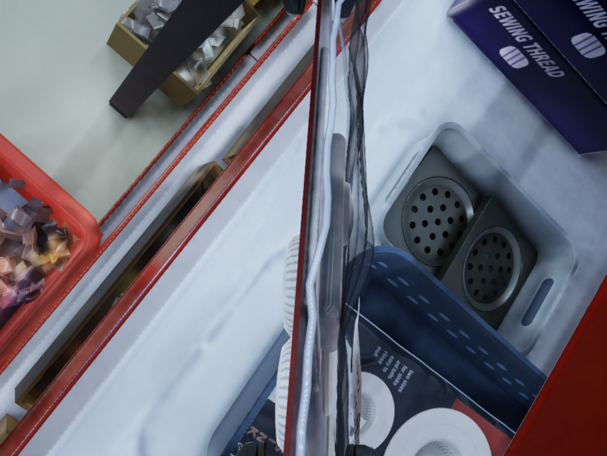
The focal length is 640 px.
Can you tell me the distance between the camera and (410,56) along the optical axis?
58.3 centimetres

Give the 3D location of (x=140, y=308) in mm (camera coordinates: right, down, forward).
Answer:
(-122, 60, 482)

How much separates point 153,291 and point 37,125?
0.721m

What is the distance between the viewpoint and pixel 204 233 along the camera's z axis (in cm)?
50.3

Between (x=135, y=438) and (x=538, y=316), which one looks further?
(x=538, y=316)

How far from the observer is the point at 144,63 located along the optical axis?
849 millimetres

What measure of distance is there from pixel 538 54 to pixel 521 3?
2.33 inches

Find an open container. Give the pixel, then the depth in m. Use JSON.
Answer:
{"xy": [102, 291], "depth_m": 0.743}

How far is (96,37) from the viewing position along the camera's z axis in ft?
3.694

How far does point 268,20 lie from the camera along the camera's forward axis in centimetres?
125.9

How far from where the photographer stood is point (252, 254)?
519 mm

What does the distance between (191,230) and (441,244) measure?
0.763 feet

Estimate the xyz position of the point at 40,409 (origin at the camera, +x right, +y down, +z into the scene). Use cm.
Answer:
(-18.7, 12.9, 45.7)

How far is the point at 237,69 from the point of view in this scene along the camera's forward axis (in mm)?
1163

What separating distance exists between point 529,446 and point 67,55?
1.056 meters

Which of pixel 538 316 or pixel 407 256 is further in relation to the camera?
pixel 538 316

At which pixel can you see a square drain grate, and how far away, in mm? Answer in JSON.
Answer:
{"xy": [455, 266], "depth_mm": 565}

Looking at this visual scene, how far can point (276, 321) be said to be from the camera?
52.7 cm

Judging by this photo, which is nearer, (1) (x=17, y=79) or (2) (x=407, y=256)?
(2) (x=407, y=256)
